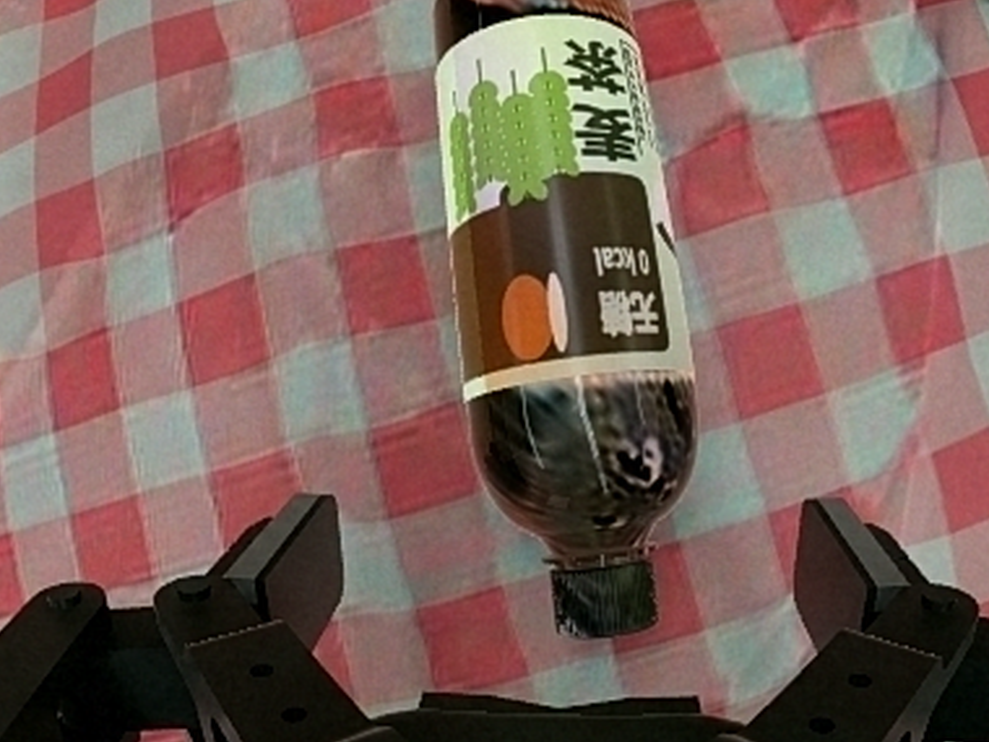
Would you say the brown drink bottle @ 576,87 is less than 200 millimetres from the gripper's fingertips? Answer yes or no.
yes
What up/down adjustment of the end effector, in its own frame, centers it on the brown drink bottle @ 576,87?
up by 90 millimetres
